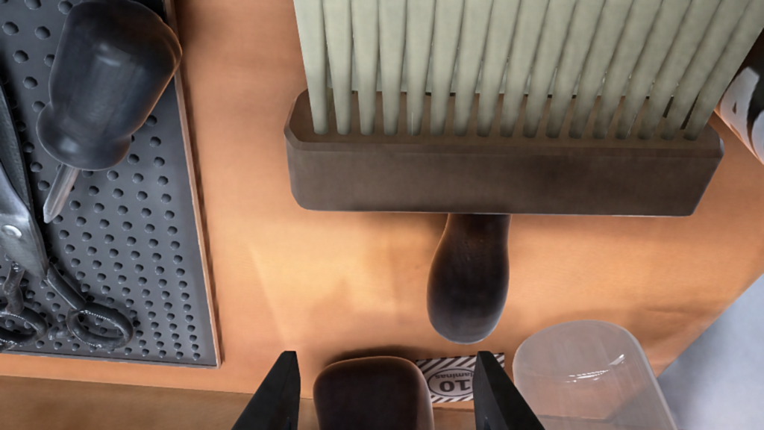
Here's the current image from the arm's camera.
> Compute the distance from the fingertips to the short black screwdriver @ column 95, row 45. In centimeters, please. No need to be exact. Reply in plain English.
Measured at the fingertips, my distance to the short black screwdriver @ column 95, row 45 is 10 centimetres.
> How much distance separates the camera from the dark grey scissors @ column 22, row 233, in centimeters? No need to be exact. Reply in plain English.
The z-distance from the camera to the dark grey scissors @ column 22, row 233 is 17 centimetres.
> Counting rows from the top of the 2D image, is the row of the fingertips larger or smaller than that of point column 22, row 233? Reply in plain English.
The row number is larger for the fingertips.
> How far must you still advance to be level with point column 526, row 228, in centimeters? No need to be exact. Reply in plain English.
Along the tool axis, point column 526, row 228 sits beyond the tool tip by 7 centimetres.
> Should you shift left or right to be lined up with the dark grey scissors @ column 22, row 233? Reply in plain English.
In the photo, the dark grey scissors @ column 22, row 233 are found to the left of the gripper.
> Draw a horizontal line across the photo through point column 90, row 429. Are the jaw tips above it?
Yes.
